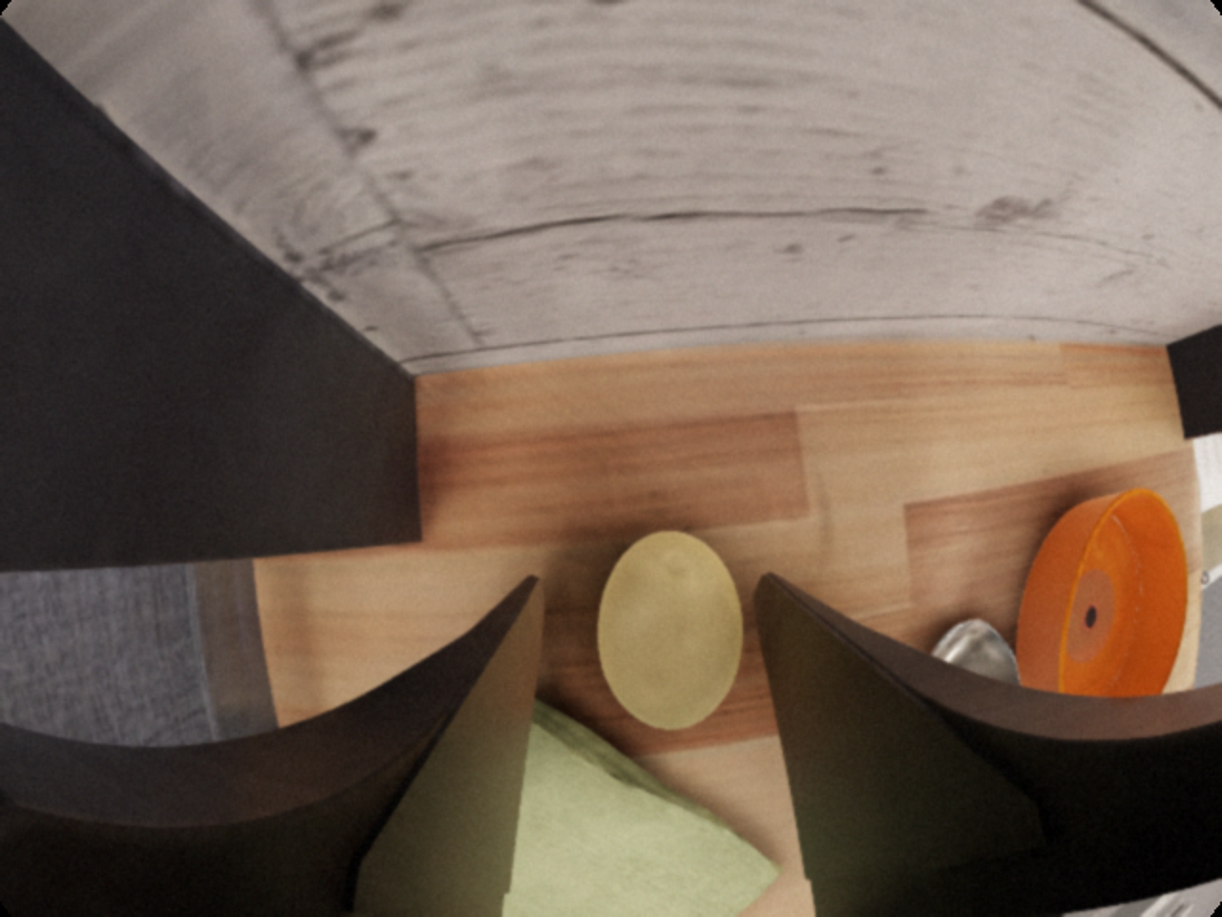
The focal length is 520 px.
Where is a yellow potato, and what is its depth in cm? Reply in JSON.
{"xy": [648, 658], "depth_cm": 10.0}
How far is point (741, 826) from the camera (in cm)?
12.2
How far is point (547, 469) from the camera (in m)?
0.134
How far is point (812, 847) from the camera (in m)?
0.074
